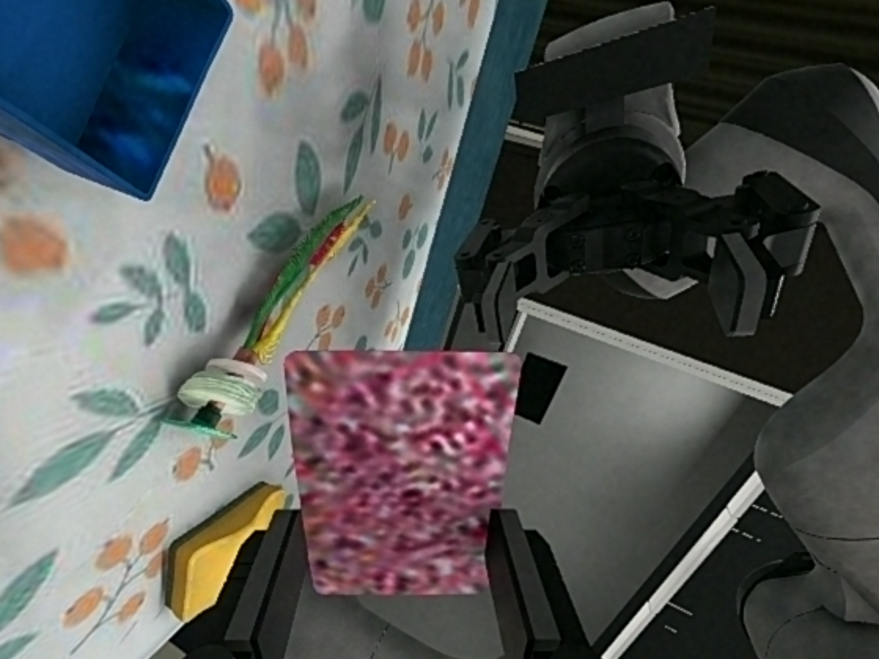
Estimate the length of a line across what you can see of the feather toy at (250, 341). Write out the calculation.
True span ≈ 15.1 cm
Opposite edges: (197, 432), (327, 215)
Span in the image = sqrt((327 - 197)^2 + (432 - 215)^2) = 253 px
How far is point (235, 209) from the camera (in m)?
0.21
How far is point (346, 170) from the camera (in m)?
0.29
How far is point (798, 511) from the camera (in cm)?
31.0
